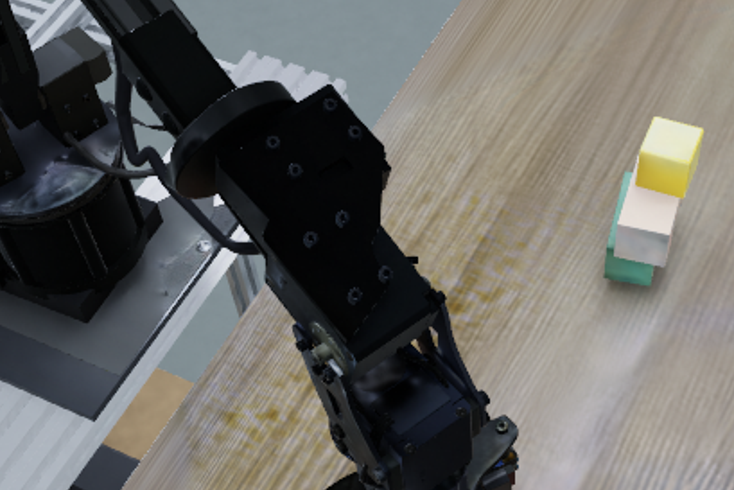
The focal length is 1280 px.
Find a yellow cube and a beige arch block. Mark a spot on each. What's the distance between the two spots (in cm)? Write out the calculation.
Yellow cube: at (670, 140), depth ≈ 71.2 cm
Beige arch block: at (648, 218), depth ≈ 72.3 cm
Difference in the image plane ≈ 4.3 cm
Depth difference = 72.3 − 71.2 = 1.1 cm
Distance = √(difference in the image plane² + depth difference²) = √(4.3² + 1.1²) = 4.4 cm
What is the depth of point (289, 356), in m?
0.758
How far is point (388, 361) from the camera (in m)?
0.439
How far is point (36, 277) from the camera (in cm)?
74.9
